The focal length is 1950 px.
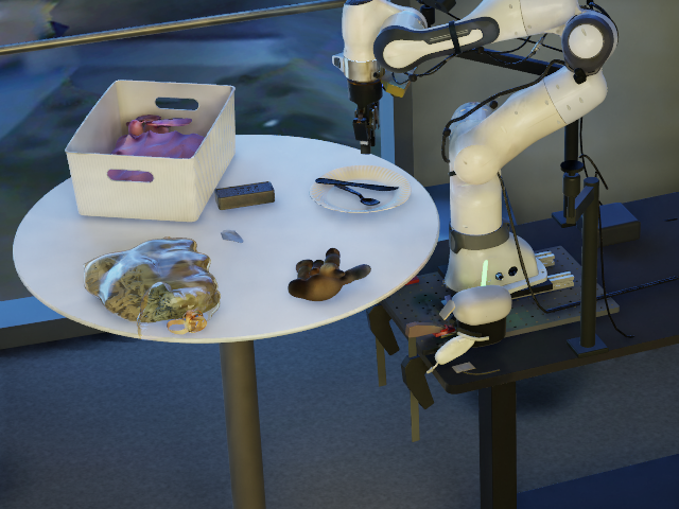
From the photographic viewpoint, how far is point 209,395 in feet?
18.482

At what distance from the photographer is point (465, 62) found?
589.4 centimetres

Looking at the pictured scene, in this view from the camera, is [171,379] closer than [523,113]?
No

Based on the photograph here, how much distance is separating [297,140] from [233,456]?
0.750m

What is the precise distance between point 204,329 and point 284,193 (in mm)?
586

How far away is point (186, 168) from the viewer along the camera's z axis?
4.153m

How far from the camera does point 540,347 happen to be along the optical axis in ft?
13.488

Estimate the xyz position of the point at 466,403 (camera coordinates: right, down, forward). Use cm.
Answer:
(36.0, 42.4, 554.5)

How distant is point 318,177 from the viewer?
439.5cm

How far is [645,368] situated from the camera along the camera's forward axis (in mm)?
5670

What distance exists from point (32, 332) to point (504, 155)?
2289 millimetres

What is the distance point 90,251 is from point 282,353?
1743 millimetres

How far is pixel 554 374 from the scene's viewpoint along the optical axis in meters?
5.659

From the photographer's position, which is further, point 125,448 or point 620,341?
point 125,448

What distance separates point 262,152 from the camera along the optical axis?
14.831 ft

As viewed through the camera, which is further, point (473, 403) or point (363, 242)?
point (473, 403)

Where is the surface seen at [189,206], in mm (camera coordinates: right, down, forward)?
(-324, -104, 4206)
